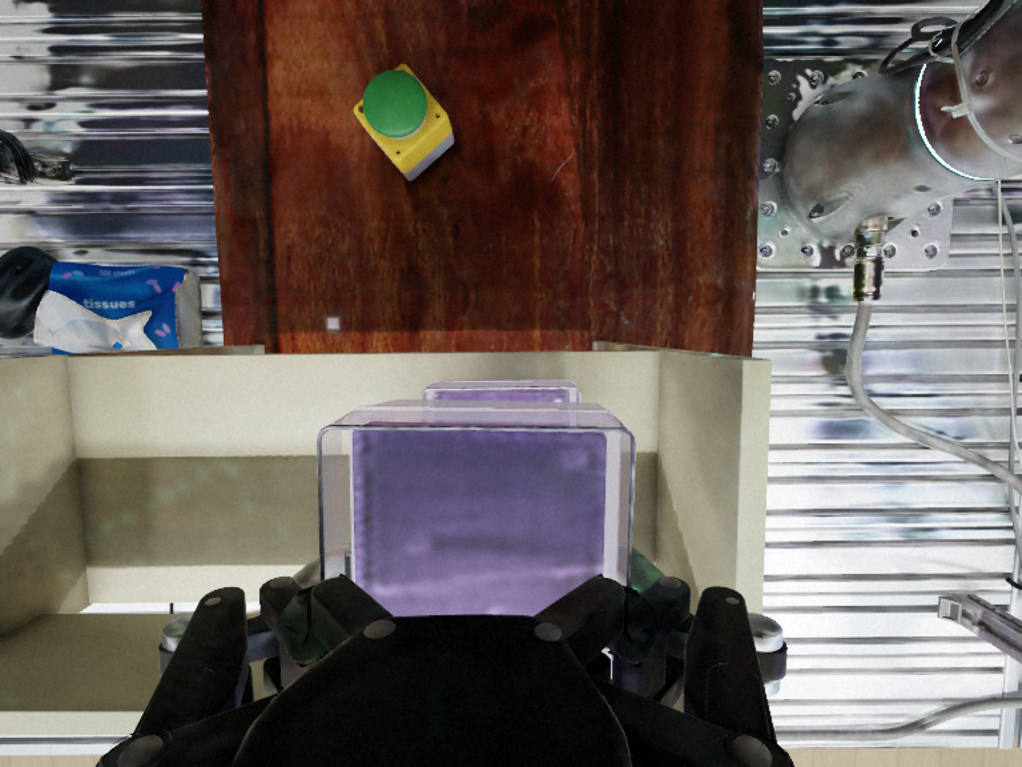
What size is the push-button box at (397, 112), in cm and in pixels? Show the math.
Real size ≈ 10.1 cm
Endpoints: (371, 80), (436, 158)
Size in pixels = √((436 - 371)² + (158 - 80)²) = 102 px
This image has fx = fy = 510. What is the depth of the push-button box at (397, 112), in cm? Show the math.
Distance from the camera = focal length · real size / size in pixels = 510 · 10.1 / 102 = 50.5 cm
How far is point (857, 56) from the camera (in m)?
0.563
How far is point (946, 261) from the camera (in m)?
0.568
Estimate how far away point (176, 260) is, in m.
0.585
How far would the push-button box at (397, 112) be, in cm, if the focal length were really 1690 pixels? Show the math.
Distance from the camera = focal length · real size / size in pixels = 1690 · 10.1 / 102 = 167.3 cm
